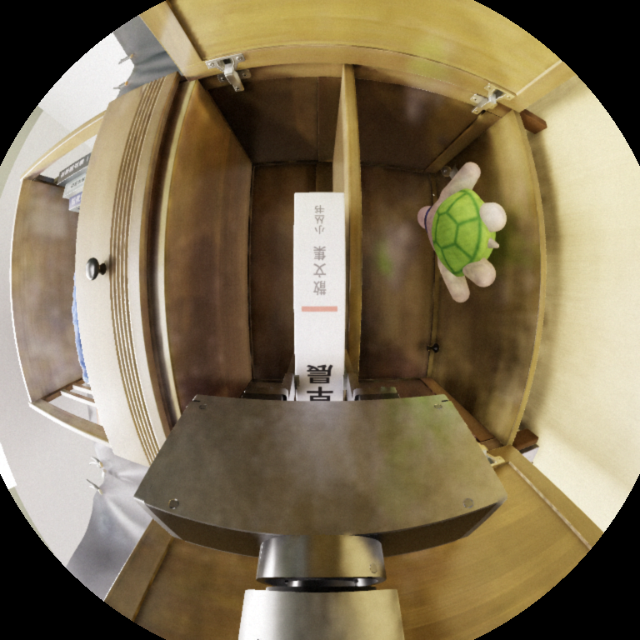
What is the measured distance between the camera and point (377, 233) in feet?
1.80

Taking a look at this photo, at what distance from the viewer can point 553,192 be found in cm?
23.4

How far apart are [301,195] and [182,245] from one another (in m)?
0.19

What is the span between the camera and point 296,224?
161 millimetres

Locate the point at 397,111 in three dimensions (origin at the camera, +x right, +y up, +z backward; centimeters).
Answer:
(13.1, 35.4, -29.4)

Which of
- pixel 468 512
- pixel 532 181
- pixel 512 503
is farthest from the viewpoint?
pixel 532 181

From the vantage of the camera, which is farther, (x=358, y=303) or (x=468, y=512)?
(x=358, y=303)

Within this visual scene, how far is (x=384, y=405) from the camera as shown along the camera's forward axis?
0.393 ft

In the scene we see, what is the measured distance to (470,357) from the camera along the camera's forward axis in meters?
0.42

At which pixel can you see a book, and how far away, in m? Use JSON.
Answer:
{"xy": [327, 278], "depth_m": 0.167}

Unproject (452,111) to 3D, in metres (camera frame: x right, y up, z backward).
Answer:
(0.220, 0.348, -0.259)

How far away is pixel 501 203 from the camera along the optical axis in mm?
295

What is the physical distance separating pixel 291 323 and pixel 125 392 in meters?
0.40

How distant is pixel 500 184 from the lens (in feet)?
0.94

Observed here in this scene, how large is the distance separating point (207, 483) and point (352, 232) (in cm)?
22.8

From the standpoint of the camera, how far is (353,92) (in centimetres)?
19.9

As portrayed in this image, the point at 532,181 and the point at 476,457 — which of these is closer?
the point at 476,457

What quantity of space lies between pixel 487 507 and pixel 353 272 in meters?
0.21
